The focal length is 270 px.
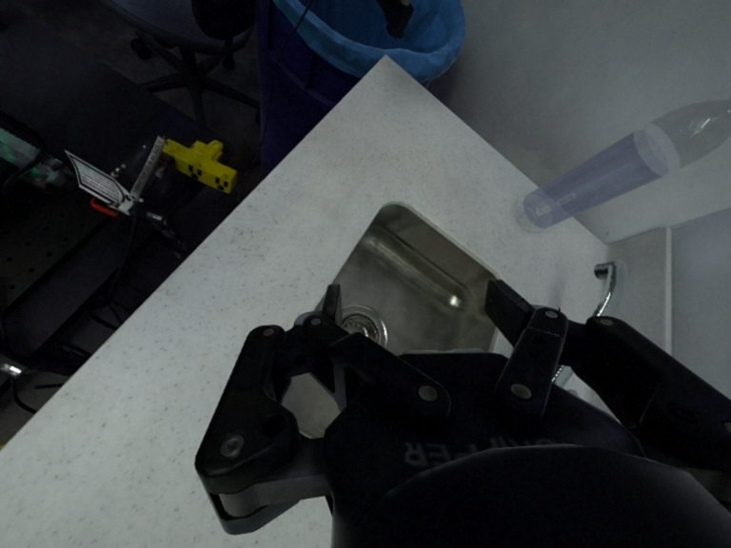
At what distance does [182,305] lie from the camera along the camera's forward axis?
0.958ft

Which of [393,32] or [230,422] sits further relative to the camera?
[393,32]

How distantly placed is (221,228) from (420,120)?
15.64 inches

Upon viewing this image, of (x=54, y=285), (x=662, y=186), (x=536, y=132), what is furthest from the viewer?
(x=536, y=132)

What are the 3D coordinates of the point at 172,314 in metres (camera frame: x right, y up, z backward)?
(-0.202, -0.042, -0.287)

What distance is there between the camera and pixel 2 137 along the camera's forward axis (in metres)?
0.349

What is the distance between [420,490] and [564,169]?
0.845m

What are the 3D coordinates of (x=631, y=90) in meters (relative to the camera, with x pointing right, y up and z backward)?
(0.529, 0.364, -0.545)

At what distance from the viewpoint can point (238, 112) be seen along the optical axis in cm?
133.3

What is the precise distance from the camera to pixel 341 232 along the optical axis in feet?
1.257

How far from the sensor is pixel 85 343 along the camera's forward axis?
907 mm

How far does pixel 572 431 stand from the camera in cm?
7.0

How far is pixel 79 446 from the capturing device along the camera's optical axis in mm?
237

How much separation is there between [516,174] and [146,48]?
5.333ft

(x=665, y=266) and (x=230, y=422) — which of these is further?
(x=665, y=266)

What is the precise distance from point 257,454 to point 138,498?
11.51 inches

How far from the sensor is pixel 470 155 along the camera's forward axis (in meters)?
0.528
